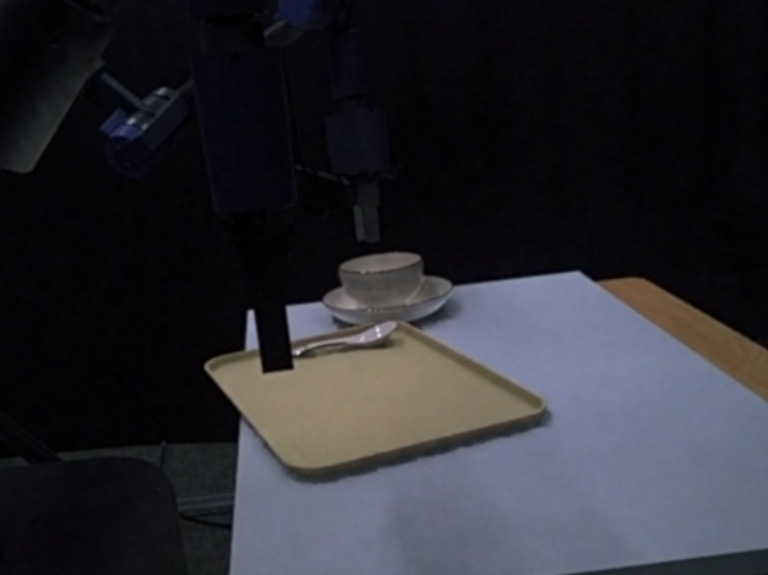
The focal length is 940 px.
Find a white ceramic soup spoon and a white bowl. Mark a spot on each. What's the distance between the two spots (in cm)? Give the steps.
White ceramic soup spoon: pixel (384, 333), depth ≈ 117.4 cm
White bowl: pixel (368, 283), depth ≈ 123.4 cm
Offset in the image plane ≈ 6.8 cm
Depth offset = 123.4 - 117.4 = 6.0 cm
Total distance = sqrt(offset in the image plane^2 + depth offset^2) = sqrt(6.8^2 + 6.0^2) = 9.1 cm
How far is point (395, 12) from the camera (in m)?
2.192
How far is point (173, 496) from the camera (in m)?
1.252
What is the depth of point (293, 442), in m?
0.898
